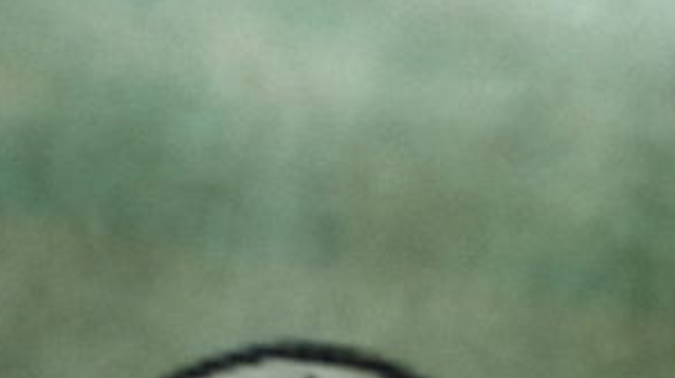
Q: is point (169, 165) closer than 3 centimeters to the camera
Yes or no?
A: No
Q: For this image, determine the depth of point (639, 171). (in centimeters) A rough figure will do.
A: 5 centimeters
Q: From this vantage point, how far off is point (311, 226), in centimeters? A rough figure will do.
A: 5 centimeters
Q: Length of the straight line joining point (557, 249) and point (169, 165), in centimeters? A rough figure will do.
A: 1 centimeter
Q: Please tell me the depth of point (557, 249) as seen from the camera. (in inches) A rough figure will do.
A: 2 inches
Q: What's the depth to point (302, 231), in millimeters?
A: 46 millimeters
